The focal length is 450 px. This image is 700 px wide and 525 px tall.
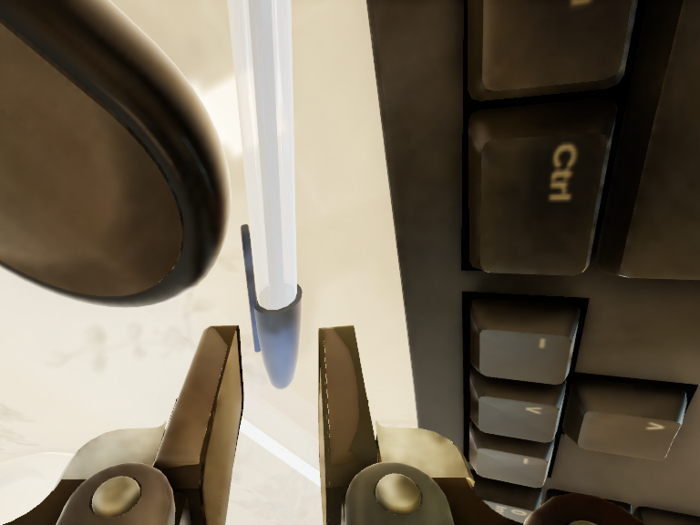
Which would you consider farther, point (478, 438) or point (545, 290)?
point (478, 438)

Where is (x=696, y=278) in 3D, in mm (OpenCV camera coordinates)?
(46, 2, 66)

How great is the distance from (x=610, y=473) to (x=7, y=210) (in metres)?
0.13

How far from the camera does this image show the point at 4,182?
0.06 m

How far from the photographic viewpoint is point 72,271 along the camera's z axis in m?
0.07

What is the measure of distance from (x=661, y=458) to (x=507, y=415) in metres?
0.03

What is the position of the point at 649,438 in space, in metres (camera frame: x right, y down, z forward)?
(0.054, 0.032, 0.089)

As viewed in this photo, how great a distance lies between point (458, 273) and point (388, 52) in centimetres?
3.9

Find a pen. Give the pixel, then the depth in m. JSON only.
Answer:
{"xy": [279, 285], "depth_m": 0.099}

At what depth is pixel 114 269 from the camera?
0.235 ft

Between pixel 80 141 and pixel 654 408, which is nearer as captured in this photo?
pixel 80 141

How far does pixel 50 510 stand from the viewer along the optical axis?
0.169 feet

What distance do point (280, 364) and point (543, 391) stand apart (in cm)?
6.0

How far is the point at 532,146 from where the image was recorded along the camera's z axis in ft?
0.20

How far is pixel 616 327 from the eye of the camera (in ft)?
0.27

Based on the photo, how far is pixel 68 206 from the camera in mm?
64

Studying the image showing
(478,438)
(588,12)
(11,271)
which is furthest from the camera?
(478,438)

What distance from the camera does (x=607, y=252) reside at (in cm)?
7.0
